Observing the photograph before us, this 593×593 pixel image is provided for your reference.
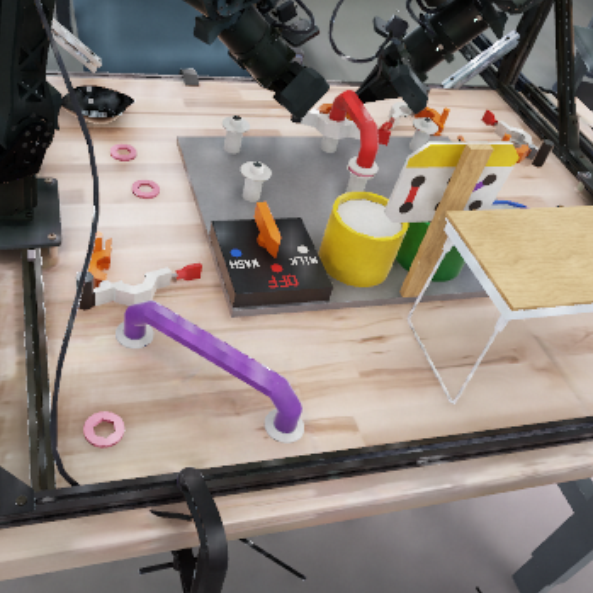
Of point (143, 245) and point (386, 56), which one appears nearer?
point (143, 245)

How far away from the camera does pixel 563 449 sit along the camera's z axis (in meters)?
0.72

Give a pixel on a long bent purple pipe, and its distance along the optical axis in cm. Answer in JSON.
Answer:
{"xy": [158, 316], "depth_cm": 65.0}

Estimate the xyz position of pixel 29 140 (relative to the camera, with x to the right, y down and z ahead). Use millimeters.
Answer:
(-273, -160, 671)

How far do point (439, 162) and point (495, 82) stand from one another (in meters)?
0.70

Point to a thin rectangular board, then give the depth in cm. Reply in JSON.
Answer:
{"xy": [410, 191], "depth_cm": 71.4}

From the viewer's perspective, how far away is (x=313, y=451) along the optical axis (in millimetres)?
649

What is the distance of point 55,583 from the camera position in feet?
4.17

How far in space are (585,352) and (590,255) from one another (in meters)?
0.18

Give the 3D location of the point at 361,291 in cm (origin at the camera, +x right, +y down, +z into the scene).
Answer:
(7.5, -0.6, 80.4)

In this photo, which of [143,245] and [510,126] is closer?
[143,245]

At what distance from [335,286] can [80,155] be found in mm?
399

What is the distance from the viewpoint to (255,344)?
0.73 meters

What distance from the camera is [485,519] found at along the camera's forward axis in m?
1.59

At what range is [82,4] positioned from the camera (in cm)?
191.0

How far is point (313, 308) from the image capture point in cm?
77.7

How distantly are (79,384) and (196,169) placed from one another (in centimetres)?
38.0

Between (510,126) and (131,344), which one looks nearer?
(131,344)

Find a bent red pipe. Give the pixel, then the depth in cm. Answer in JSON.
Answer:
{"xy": [359, 165], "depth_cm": 90.2}

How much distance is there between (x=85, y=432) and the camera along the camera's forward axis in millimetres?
602
